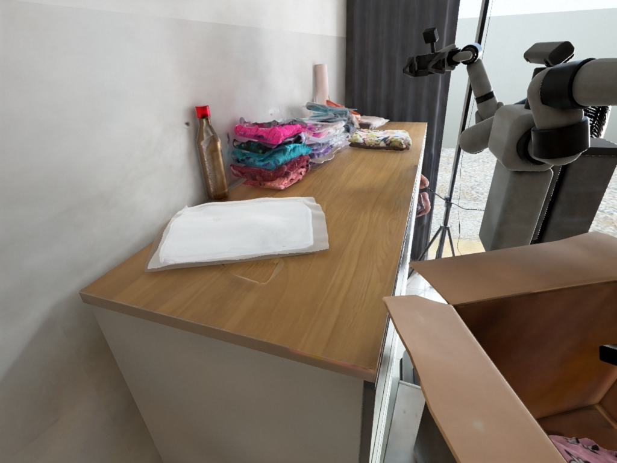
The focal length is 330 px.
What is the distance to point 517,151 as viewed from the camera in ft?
2.51

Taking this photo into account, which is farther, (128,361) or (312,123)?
(312,123)

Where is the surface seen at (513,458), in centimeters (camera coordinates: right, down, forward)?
(15.2, 16.8, 24.2)

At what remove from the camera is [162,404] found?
622mm

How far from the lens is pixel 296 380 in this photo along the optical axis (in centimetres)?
44.2

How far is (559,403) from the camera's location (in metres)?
0.61

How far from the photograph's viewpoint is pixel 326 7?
1538 millimetres

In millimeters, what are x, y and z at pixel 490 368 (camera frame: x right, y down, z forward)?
(183, 138, 328)

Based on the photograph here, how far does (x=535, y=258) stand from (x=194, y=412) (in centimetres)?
63.4

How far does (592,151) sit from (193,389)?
1004 mm

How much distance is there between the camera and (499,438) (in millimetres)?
253

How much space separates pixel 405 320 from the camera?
33.9 centimetres

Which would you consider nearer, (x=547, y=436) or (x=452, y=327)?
(x=547, y=436)

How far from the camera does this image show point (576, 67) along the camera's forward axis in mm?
585

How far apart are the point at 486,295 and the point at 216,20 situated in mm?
845

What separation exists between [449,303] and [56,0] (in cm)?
68.8

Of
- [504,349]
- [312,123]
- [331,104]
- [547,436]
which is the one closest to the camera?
[547,436]
